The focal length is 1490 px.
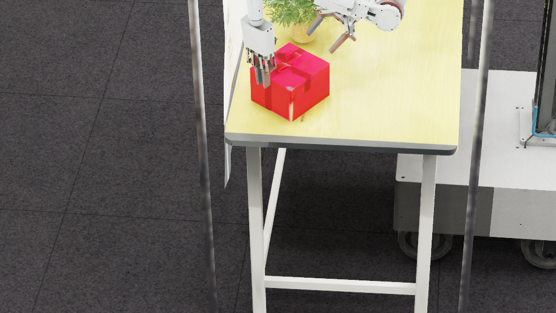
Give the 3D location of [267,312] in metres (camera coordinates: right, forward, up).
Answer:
(-0.031, 4.427, -0.463)

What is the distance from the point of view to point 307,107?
3960mm

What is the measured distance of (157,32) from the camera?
5533 millimetres

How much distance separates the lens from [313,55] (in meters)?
3.975

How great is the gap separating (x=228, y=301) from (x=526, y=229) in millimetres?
907

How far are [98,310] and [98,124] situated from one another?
890 millimetres

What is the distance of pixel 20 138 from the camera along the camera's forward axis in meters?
5.075

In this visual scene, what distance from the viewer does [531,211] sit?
4.282 metres

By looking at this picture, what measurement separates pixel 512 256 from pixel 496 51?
1.068 m

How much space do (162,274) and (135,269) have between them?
8.6cm

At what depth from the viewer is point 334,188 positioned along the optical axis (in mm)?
4848

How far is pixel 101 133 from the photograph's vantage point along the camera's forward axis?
16.689 ft

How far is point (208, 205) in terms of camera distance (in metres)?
3.964

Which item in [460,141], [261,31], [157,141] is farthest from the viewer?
[157,141]

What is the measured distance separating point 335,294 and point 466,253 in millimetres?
617

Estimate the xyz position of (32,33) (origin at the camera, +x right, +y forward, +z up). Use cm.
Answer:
(-91.1, 554.2, 45.5)

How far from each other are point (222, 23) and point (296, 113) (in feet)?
5.596

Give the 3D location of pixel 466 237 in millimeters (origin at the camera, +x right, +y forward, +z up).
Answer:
(499, 3946, -213)

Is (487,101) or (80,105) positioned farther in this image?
(80,105)

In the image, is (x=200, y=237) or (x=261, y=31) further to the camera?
(x=200, y=237)

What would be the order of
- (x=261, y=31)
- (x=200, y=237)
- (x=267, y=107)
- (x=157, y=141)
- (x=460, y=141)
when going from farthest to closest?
1. (x=157, y=141)
2. (x=200, y=237)
3. (x=460, y=141)
4. (x=267, y=107)
5. (x=261, y=31)

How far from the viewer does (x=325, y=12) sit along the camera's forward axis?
13.106ft

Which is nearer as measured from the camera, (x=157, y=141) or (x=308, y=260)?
(x=308, y=260)
